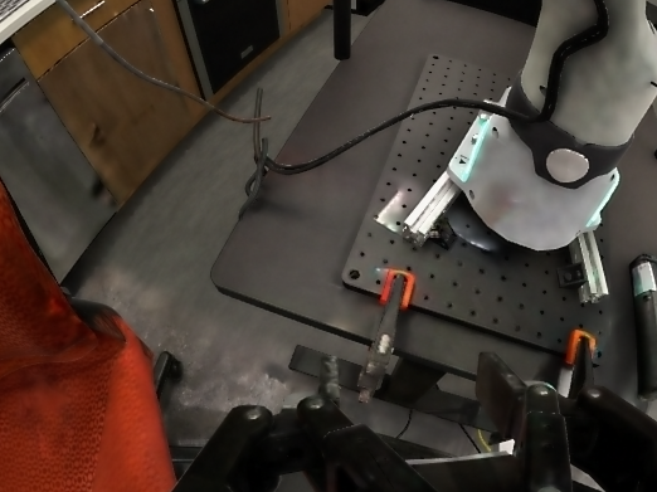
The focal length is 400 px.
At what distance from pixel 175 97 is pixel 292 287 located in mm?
1252

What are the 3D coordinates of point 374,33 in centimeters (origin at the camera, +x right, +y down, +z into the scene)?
(8.2, -39.7, 67.8)

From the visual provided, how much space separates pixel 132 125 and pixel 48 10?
529 mm

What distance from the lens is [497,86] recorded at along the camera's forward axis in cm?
57.6

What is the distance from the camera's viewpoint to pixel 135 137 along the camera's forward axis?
1275 millimetres

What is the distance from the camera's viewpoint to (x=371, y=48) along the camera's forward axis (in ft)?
2.13

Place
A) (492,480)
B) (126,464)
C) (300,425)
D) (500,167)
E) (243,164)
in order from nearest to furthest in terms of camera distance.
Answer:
(492,480), (300,425), (500,167), (126,464), (243,164)

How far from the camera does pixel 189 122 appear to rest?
150.9cm

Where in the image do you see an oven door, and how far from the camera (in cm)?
(235, 1), 137.8 cm

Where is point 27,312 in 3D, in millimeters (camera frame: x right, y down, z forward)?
(-386, 74, 411)

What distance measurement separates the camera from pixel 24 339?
1.484 feet

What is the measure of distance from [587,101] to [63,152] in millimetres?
1235

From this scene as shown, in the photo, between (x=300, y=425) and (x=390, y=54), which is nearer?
(x=300, y=425)

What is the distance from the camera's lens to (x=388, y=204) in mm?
454

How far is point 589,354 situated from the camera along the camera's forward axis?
0.33 metres

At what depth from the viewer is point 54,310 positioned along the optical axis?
44.8 cm

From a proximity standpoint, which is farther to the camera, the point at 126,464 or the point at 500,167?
the point at 126,464

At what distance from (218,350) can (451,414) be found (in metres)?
0.69
